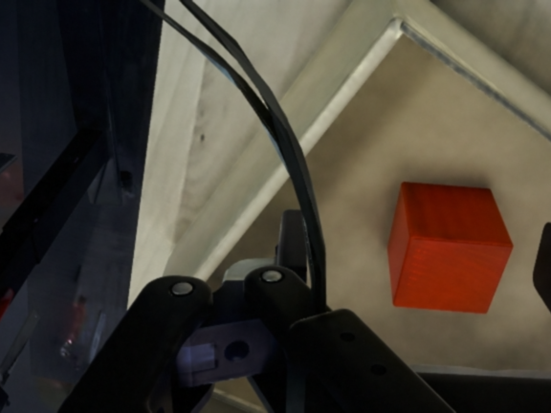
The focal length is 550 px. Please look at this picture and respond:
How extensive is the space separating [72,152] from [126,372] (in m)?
1.138

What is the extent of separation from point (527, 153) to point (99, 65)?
101.6 cm

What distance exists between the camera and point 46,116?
4.384ft

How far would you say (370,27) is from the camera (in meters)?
0.200

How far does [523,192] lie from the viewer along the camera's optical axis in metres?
0.301

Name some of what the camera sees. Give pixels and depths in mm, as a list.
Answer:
- red block (446, 263): 272 mm

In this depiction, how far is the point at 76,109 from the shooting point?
3.944ft

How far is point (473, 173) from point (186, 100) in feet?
0.533

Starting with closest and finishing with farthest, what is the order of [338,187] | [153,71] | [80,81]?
[338,187] → [80,81] → [153,71]

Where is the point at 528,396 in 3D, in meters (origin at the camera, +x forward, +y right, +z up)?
(0.088, 0.042, -0.031)

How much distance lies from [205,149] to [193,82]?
0.132 ft

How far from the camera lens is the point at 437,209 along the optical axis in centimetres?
28.4

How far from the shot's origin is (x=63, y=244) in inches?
62.33

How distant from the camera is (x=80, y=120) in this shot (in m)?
1.218

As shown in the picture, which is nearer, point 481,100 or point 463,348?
point 481,100

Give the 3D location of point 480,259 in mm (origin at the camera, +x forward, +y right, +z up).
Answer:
(269, 103, -27)

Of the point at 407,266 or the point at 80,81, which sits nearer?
the point at 407,266

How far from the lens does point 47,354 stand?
6.228 feet
